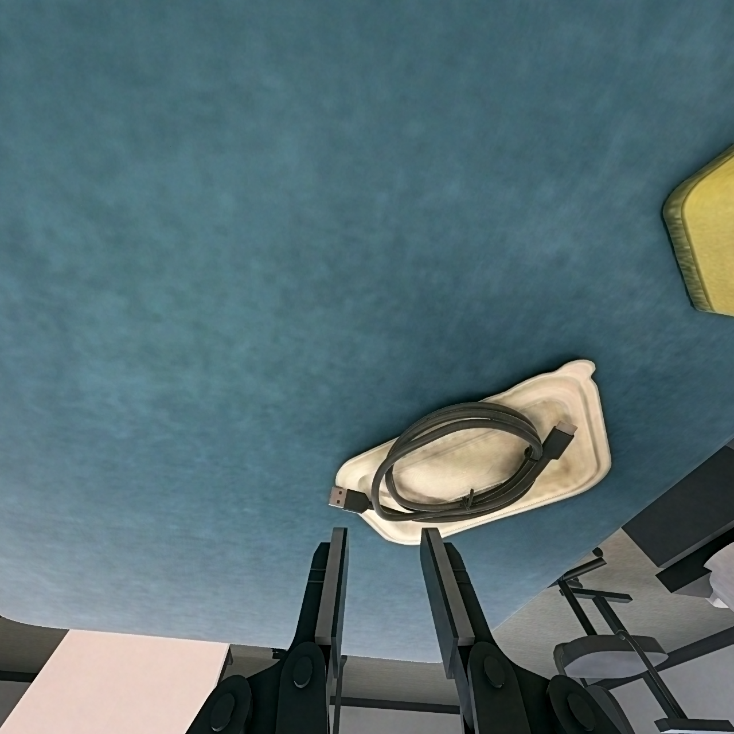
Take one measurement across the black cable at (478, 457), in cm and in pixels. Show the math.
Physical size ≈ 16.2 cm
Opposite edges: (330, 495), (573, 434)
Size in the image = √((573 − 330)² + (495 − 434)²) = 251 px
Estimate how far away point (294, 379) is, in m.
0.140
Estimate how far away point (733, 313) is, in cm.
10.3
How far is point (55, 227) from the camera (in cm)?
10.6
